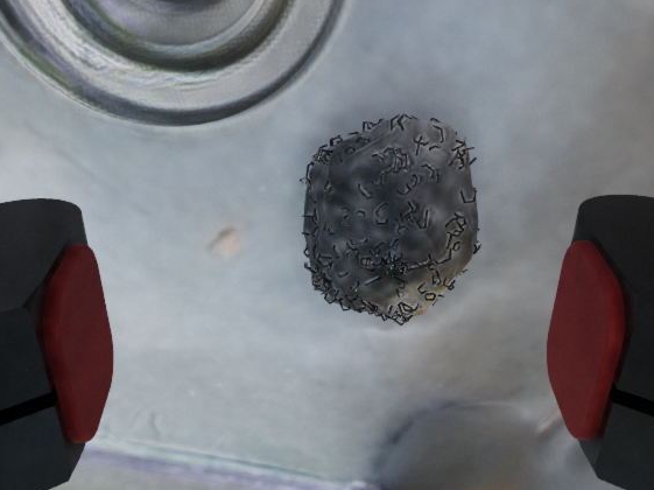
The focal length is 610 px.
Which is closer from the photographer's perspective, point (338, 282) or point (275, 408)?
point (338, 282)

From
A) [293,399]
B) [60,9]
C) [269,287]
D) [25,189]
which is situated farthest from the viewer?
[293,399]

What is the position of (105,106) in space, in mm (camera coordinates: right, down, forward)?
(-79, -49, 218)

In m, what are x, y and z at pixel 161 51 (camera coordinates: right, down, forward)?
(-0.060, -0.070, 0.224)

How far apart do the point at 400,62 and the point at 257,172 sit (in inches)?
2.67

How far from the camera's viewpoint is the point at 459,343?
0.291 meters

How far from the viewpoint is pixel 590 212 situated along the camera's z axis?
12.6 cm

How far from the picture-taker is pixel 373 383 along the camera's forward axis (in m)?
0.307

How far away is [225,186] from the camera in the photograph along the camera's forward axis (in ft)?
0.792

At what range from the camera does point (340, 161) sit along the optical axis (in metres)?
0.207

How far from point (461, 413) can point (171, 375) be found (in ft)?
0.493

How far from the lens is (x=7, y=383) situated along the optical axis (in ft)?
0.318

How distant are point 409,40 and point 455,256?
0.248ft

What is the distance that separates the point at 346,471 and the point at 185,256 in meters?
0.167

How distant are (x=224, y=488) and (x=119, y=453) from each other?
6.0cm

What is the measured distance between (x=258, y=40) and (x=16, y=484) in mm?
161

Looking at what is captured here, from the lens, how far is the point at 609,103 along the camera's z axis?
8.70 inches

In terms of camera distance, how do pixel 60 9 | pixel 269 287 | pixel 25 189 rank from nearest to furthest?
pixel 60 9
pixel 25 189
pixel 269 287

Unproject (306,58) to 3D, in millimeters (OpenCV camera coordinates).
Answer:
(-7, -65, 215)

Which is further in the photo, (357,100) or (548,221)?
(548,221)

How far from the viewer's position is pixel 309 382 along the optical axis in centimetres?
30.4

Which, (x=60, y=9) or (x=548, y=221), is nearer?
(x=60, y=9)

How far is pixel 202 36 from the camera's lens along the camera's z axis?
228 millimetres
